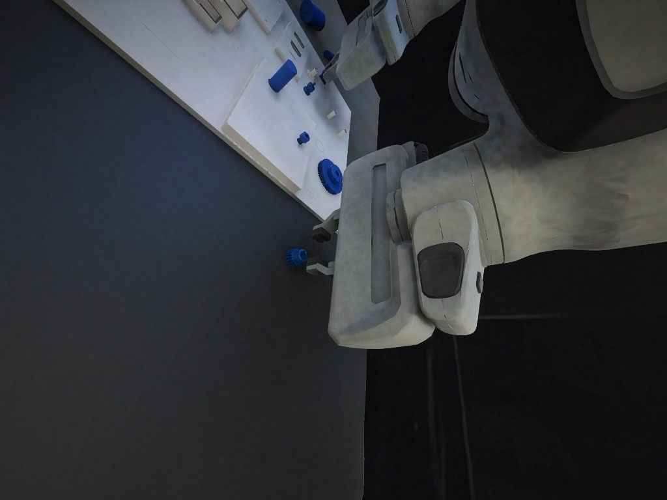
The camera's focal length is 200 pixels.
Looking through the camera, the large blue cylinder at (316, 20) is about seventeen inches away.
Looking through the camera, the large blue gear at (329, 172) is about thirteen inches away.
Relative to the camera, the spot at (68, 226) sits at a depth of five inches.
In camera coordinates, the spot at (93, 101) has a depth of five inches.
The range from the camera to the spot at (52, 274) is four inches.
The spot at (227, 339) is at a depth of seven inches.
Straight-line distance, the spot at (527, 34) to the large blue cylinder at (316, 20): twenty-two inches.
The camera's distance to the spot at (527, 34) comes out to three inches.
